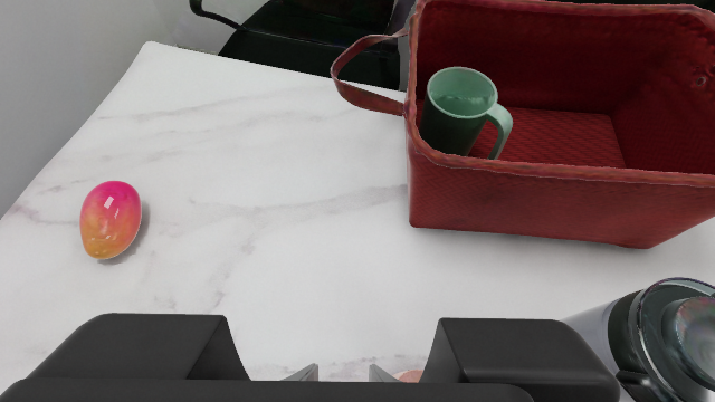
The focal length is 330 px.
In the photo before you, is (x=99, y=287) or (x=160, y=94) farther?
(x=160, y=94)

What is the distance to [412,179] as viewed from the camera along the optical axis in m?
0.360

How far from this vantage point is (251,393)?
0.116 ft

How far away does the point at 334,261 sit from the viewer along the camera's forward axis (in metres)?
0.427

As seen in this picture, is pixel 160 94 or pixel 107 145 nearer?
pixel 107 145

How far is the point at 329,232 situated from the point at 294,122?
204 millimetres

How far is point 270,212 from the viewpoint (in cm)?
46.1

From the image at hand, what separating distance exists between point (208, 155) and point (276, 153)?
103 millimetres

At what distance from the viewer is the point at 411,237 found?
0.443m

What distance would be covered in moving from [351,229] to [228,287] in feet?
0.559

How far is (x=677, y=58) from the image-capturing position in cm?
43.6

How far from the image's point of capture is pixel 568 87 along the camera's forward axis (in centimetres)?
50.6

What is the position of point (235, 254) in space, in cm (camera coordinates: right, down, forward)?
(-15.9, 6.9, 43.2)

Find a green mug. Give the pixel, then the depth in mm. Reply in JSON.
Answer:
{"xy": [449, 116], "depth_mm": 390}

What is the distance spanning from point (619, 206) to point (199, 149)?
0.549 meters

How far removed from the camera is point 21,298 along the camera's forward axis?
406 millimetres

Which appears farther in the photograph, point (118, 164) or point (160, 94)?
point (160, 94)

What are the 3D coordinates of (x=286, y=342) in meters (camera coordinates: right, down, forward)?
(-0.082, 0.162, 0.382)
